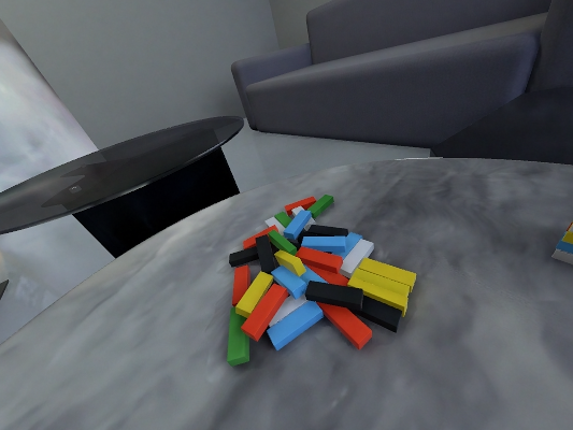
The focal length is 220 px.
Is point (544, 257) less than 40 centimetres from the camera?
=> yes
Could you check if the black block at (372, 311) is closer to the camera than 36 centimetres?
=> yes
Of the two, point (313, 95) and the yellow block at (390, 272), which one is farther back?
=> point (313, 95)
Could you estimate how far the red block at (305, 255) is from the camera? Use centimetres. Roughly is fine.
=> 25 centimetres
